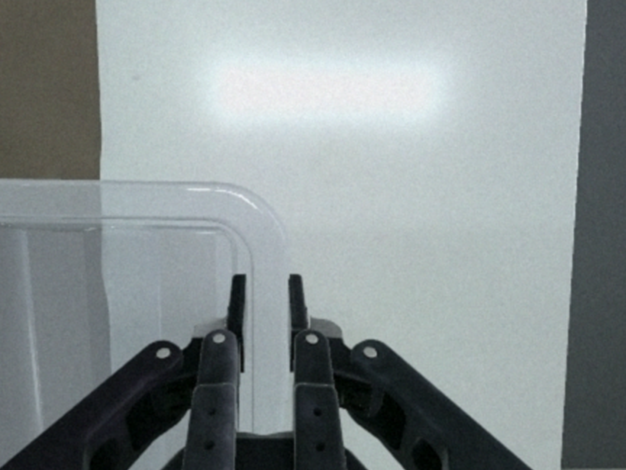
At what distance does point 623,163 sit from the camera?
123.5cm

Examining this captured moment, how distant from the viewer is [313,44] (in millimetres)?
353

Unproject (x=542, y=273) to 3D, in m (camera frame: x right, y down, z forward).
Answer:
(0.238, 0.036, 0.428)

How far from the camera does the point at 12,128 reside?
0.324 metres

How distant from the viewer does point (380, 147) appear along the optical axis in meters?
0.381

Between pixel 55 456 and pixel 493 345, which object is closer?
pixel 55 456

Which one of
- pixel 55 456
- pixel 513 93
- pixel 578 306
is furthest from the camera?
pixel 578 306

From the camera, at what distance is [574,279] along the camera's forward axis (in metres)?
1.286

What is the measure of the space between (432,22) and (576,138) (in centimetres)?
19.0

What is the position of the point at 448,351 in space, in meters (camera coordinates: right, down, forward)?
(0.142, 0.122, 0.431)

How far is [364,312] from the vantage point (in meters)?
0.411

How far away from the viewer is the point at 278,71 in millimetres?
353

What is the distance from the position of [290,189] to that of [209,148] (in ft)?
0.309

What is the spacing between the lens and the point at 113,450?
10.6 centimetres

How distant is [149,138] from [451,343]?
0.389 meters

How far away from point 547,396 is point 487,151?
0.913ft

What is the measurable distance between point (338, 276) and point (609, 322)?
1314 mm

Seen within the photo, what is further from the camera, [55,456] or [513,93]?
[513,93]

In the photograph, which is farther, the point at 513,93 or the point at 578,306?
the point at 578,306

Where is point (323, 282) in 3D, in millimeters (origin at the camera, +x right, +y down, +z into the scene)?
(8, 47, 399)

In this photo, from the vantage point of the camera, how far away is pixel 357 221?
0.392 meters

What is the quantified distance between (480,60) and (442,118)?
2.66 inches

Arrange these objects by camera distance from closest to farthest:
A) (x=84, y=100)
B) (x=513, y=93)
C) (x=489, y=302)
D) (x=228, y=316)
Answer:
(x=228, y=316) < (x=84, y=100) < (x=513, y=93) < (x=489, y=302)
